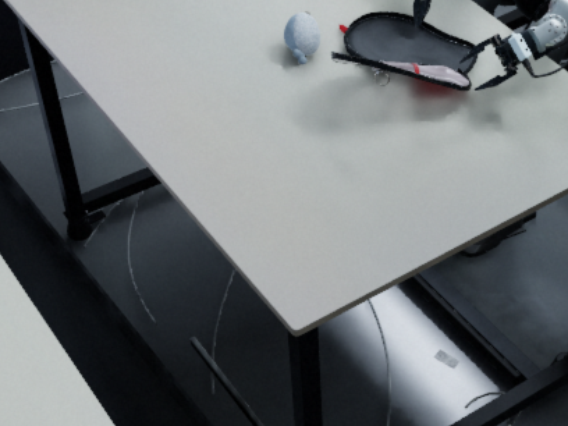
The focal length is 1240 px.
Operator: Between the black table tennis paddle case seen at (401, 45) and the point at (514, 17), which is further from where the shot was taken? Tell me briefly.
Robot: The point at (514, 17), I'd say.
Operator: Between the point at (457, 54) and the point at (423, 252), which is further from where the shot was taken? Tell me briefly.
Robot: The point at (457, 54), I'd say.
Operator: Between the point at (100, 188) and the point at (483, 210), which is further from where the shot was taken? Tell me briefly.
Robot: The point at (100, 188), I'd say.
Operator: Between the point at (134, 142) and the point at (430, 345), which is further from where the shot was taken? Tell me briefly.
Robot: The point at (430, 345), I'd say.
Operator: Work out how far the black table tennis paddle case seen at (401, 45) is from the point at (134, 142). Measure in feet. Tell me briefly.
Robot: Straight line: 1.9 feet.
